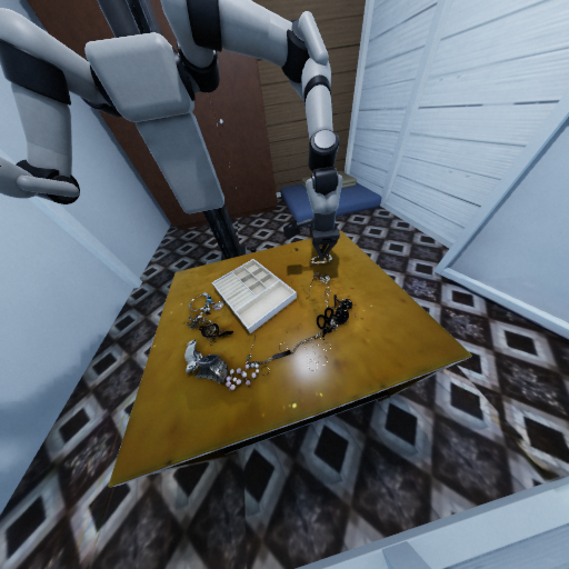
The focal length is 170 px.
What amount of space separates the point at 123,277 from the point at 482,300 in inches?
93.91

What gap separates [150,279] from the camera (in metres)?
1.42

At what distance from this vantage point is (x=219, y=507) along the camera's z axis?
54.4 cm

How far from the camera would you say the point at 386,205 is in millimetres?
1756

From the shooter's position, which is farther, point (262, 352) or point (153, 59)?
point (153, 59)

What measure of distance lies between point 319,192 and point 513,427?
1.05 meters

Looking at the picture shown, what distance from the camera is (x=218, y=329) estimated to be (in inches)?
16.33

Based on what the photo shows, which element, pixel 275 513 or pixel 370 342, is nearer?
pixel 370 342

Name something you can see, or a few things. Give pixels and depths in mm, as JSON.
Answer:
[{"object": "silver wristwatch", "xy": [216, 365], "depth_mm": 339}, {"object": "white jewelry tray", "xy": [258, 305], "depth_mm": 454}]

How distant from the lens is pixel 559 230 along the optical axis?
2.171ft

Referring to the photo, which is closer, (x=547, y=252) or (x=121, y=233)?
(x=547, y=252)

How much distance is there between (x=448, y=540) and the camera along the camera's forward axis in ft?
1.42

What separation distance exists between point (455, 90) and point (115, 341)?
2662 millimetres

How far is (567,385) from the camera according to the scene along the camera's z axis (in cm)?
64.9

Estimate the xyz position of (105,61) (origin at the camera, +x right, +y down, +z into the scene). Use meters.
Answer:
(-0.423, -0.525, 0.389)

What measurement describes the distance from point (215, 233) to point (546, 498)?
1458 millimetres

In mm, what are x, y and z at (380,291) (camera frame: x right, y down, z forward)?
(257, 19, 441)

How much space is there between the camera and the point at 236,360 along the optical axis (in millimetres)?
362
